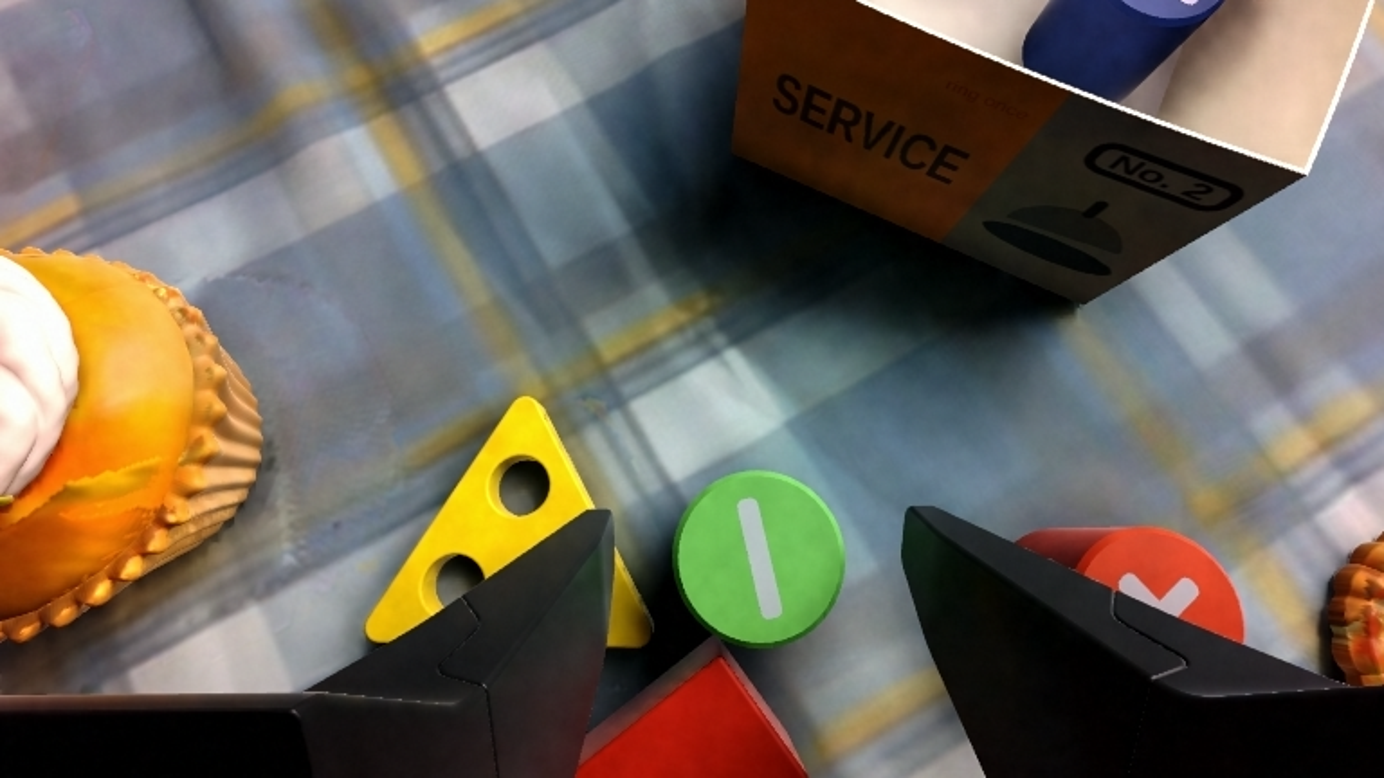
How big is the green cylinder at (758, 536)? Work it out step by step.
Real size ≈ 2.8 cm
Edge pixels: (758, 470), (758, 647)
Size in the image = 647 − 470 = 177 px
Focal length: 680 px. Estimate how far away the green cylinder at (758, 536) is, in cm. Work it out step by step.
Distance = focal length × real size ÷ size in the image = 680 × 2.8 ÷ 177 = 10.8 cm
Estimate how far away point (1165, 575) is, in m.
0.109
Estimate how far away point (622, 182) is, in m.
0.156
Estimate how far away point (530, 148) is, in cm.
15.8
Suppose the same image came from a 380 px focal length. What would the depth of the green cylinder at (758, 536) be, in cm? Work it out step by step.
Distance = focal length × real size ÷ size in the image = 380 × 2.8 ÷ 177 = 6.0 cm
